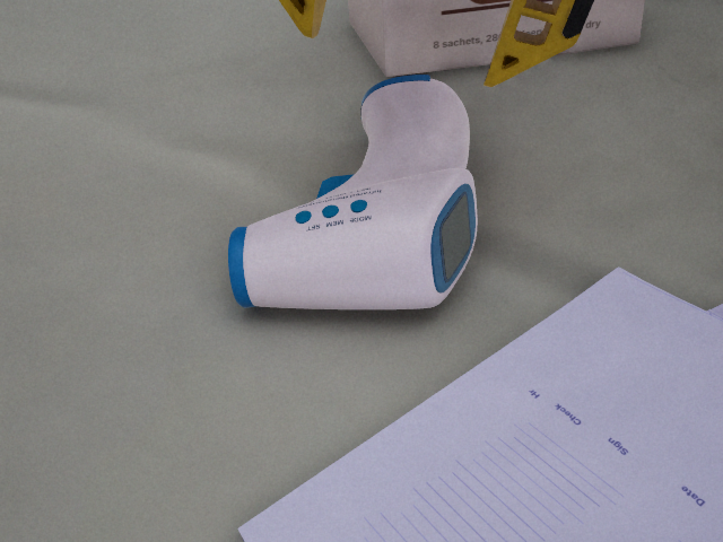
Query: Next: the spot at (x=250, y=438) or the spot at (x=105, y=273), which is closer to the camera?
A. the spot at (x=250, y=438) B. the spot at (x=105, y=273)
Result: A
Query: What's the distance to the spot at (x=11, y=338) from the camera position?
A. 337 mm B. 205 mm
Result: A
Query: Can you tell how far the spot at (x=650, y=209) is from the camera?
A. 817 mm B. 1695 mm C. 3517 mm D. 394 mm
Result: D
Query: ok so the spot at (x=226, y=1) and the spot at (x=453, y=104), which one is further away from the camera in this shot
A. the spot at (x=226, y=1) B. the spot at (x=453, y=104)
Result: A
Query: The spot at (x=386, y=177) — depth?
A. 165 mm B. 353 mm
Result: B
